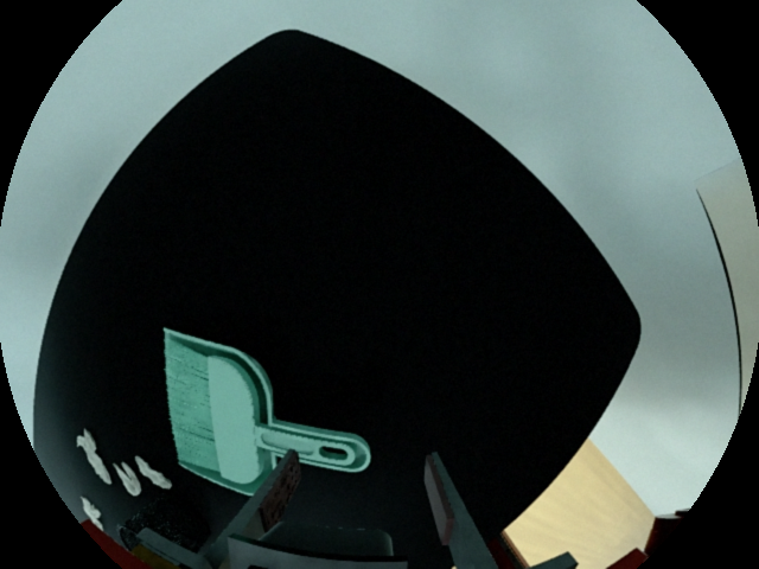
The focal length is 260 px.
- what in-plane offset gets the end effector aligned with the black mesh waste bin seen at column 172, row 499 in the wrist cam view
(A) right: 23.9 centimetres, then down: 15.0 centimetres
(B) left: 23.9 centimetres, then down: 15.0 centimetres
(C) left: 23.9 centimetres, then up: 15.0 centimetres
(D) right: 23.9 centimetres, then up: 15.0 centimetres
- (B)
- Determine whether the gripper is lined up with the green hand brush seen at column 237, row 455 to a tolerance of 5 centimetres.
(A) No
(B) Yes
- (A)
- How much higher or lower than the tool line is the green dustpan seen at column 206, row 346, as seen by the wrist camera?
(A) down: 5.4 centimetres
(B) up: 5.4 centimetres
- (B)
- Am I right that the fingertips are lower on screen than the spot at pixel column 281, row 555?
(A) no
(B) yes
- (A)
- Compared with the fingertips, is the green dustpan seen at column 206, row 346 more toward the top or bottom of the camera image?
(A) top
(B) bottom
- (A)
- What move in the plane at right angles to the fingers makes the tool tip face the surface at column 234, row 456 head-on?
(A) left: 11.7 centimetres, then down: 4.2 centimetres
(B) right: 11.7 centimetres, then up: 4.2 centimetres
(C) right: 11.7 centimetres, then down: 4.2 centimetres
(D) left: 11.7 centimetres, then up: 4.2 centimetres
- (A)
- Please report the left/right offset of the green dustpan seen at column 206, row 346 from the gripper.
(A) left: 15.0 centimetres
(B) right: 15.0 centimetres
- (A)
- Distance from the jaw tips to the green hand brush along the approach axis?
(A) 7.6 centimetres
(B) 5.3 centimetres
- (B)
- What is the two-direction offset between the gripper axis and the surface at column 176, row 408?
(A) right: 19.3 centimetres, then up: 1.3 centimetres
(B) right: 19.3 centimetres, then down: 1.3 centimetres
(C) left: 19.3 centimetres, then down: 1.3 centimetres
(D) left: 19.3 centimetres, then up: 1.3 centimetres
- (C)
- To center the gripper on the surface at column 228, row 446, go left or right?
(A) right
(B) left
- (B)
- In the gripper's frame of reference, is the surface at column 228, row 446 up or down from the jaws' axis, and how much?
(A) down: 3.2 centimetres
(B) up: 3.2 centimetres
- (A)
